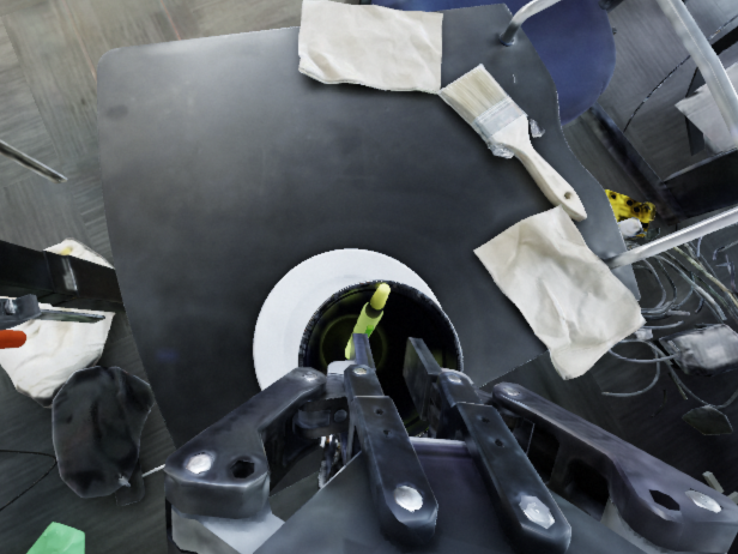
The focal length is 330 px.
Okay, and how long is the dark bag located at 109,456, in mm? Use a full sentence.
The maximum extent of the dark bag located at 109,456 is roughly 342 millimetres.
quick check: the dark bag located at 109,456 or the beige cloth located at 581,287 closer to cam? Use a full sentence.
The nearer to the camera, of the dark bag located at 109,456 and the beige cloth located at 581,287, is the beige cloth.
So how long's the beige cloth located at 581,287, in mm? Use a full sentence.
The span of the beige cloth located at 581,287 along its longest direction is 161 millimetres.
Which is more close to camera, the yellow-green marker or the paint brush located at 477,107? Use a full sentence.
From the camera's viewpoint, the closer of the yellow-green marker and the paint brush located at 477,107 is the yellow-green marker.
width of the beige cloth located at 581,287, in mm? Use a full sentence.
The estimated width of the beige cloth located at 581,287 is 95 millimetres.
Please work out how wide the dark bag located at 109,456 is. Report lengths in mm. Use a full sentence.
The dark bag located at 109,456 is roughly 241 millimetres across.
